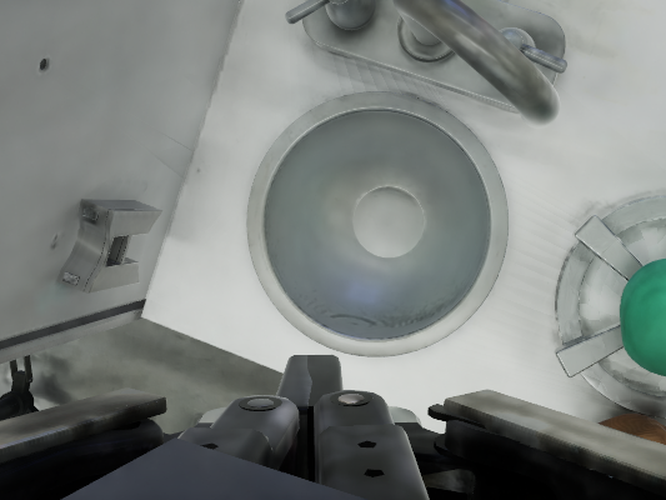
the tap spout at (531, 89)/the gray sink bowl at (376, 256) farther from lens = gray sink bowl
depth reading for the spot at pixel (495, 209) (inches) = 23
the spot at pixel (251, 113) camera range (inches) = 24
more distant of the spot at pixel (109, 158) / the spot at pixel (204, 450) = spot at pixel (109, 158)
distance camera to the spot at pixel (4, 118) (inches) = 15
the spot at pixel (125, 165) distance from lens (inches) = 21
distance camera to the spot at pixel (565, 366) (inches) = 22
